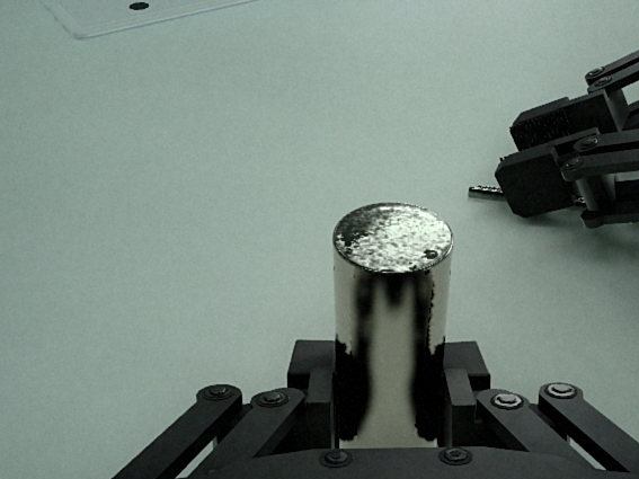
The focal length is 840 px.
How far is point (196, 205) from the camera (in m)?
0.256
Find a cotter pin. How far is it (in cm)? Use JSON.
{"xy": [479, 189], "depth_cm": 25.6}
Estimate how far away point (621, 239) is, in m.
0.243
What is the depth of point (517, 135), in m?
0.262
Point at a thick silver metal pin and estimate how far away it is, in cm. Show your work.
Pixel: (396, 259)
Opposite edges: (334, 325), (446, 325)
Size in pixels = 446 - 334 = 112 px
Actual size ≈ 1.9 cm
Distance from the camera = focal length · actual size / size in pixels = 840 · 1.9 / 112 = 14.2 cm
